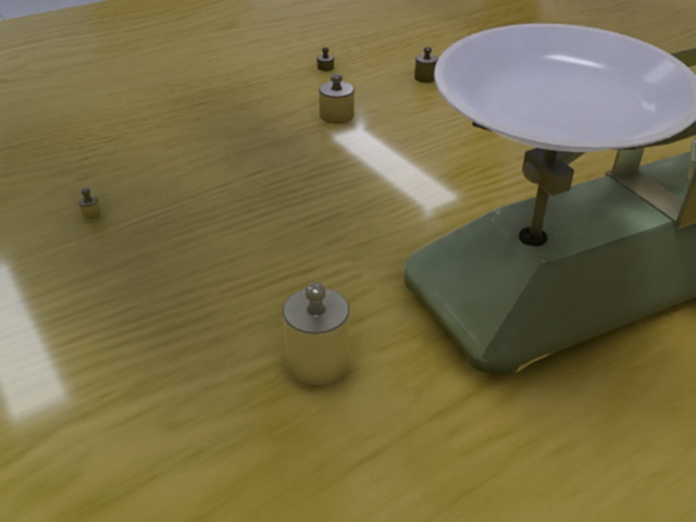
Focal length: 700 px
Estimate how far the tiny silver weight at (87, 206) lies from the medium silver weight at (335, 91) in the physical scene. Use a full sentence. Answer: Going straight from the medium silver weight at (335, 91) to the tiny silver weight at (87, 206) covers 15.1 centimeters.
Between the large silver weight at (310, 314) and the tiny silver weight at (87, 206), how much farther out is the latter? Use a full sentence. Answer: Seen from the camera, the tiny silver weight at (87, 206) lies further off than the large silver weight at (310, 314) by about 8.4 centimeters.
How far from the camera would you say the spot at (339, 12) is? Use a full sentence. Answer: From the lens, the spot at (339, 12) is about 54.1 centimeters away.
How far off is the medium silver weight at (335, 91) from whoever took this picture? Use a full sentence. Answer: In camera coordinates, the medium silver weight at (335, 91) has a depth of 39.4 centimeters.
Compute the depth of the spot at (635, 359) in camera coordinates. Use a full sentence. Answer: The spot at (635, 359) appears at a camera distance of 26.0 centimeters.
